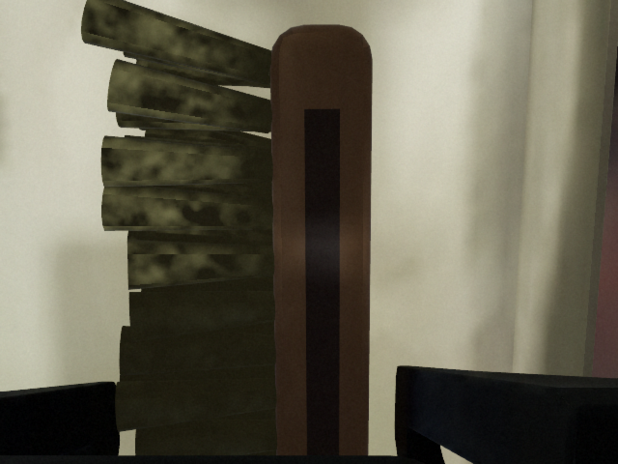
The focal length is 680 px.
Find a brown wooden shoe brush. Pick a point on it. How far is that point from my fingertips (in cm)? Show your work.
Where the fingertips would meet: at (256, 407), depth: about 12.9 cm
Brown wooden shoe brush: at (283, 293), depth: about 10.1 cm
Ahead = object depth - fingertip depth = 10.1 - 12.9 = -2.8 cm
Right of the fingertips: about 0.6 cm
Down from the fingertips: about -2.4 cm
Total distance = sqrt(ahead^2 + right^2 + down^2) = sqrt((-2.8)^2 + 0.6^2 + (-2.4)^2) = 3.7 cm
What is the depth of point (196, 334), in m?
0.104
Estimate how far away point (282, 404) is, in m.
0.105
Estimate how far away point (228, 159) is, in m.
0.099
